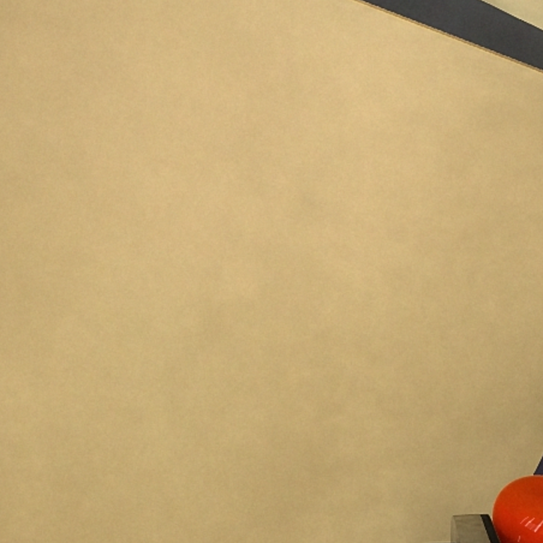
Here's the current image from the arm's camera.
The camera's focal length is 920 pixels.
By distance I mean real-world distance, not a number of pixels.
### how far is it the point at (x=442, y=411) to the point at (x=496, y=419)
0.5 in

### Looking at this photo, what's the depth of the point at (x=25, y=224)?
8.9 in

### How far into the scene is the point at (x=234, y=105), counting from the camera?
8.3 in

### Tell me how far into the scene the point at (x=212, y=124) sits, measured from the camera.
8.4 in

